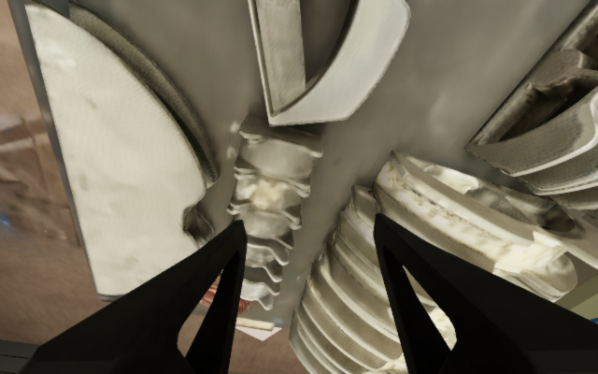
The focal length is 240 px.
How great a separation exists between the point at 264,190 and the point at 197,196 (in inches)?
1.88

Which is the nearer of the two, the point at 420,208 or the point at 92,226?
the point at 420,208

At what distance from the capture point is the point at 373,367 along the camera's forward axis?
0.211m

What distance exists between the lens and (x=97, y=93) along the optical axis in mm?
135

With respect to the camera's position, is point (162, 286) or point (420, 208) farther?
point (420, 208)

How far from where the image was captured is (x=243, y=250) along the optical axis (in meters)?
0.114

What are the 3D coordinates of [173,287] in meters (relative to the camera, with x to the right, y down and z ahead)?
(-0.033, 0.026, 0.063)

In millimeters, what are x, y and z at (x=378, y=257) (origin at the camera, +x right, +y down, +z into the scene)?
(37, 32, 111)

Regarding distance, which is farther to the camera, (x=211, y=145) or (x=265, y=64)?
(x=211, y=145)

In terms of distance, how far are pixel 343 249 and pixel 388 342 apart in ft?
0.295

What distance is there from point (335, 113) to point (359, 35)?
1.53 inches

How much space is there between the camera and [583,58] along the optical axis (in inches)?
5.12

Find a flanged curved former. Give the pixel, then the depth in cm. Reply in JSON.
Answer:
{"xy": [566, 196], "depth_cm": 15.9}

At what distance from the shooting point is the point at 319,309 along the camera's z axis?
0.796 feet

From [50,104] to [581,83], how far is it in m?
0.297

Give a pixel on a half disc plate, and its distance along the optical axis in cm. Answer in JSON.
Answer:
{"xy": [83, 59], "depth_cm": 12.6}

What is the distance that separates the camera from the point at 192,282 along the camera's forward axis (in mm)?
68

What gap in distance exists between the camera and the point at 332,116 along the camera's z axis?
141 mm

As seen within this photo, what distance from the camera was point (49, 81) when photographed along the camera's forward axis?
0.132 metres

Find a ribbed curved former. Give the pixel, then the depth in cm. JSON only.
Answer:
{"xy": [348, 318], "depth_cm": 20.7}
